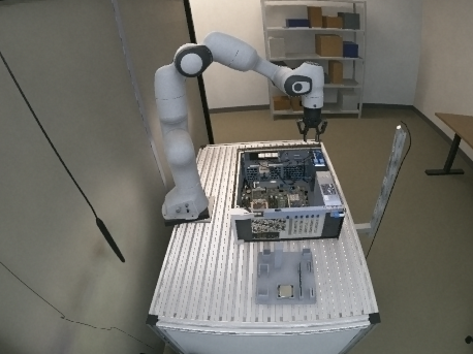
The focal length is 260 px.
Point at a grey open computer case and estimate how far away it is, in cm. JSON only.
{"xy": [270, 215], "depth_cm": 90.5}
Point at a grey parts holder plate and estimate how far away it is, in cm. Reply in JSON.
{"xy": [277, 263], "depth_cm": 86.8}
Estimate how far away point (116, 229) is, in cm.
102.0
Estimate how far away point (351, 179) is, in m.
2.448
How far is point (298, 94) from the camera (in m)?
0.879
